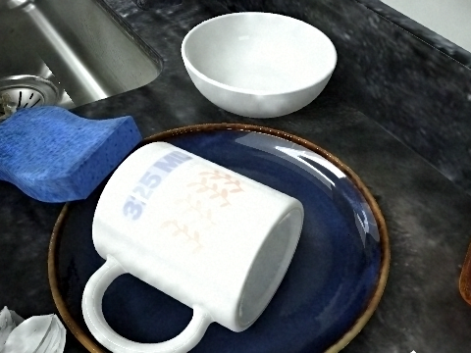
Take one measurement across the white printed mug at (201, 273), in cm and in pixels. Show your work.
Real span ≈ 11.1 cm
Opposite edges: (92, 226), (268, 303)
Apparent span = √((268 − 92)² + (303 − 226)²) = 192 px
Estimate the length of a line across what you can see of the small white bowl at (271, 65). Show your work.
Real span ≈ 12.8 cm
Opposite edges: (185, 64), (335, 64)
Apparent span = 335 − 185 = 150 px
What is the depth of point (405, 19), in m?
0.402
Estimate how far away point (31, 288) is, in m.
0.309
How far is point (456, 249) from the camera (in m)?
0.360
